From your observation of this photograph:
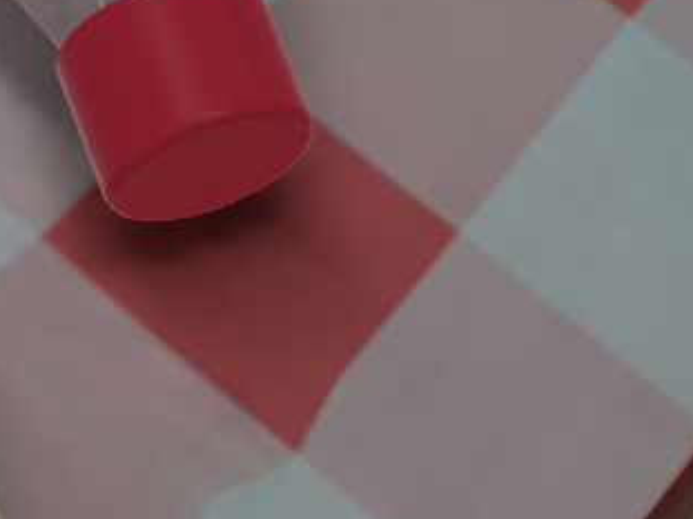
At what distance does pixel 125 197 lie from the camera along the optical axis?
0.440m

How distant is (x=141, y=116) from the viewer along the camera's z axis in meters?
0.432

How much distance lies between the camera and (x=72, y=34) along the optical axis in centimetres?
44.0

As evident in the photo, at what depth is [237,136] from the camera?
1.430 feet

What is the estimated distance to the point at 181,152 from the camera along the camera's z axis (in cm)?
43.4

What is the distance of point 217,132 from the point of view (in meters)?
0.432

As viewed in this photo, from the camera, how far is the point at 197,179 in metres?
0.443

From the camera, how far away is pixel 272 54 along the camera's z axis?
0.439 m
